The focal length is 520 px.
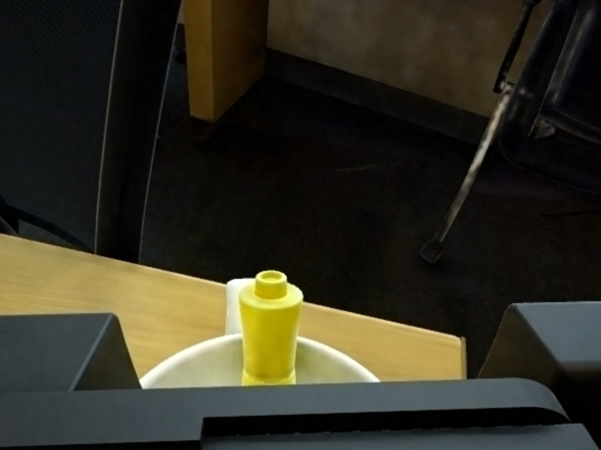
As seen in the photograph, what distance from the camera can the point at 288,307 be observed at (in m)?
0.144

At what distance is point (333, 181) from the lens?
1.465 meters

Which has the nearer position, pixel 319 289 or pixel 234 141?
pixel 319 289

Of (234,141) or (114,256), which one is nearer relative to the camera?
(114,256)

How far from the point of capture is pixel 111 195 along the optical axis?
28.1 cm

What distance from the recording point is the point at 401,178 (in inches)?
59.24

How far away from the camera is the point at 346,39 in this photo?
1.611 meters

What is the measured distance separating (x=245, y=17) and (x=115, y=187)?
54.34 inches

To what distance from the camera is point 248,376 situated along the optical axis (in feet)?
0.509

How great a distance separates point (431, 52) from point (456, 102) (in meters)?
0.177

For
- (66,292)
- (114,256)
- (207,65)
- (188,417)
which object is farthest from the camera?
(207,65)

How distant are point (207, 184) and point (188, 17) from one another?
44.6 cm

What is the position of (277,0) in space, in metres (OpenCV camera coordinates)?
(-0.072, -0.705, 1.620)

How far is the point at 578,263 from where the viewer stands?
134.4cm

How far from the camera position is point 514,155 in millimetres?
1156

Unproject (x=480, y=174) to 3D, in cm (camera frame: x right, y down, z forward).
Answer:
(53.9, -15.1, 155.4)

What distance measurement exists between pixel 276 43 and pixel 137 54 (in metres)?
1.576

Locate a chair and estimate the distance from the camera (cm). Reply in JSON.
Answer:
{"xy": [551, 117], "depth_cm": 99.1}
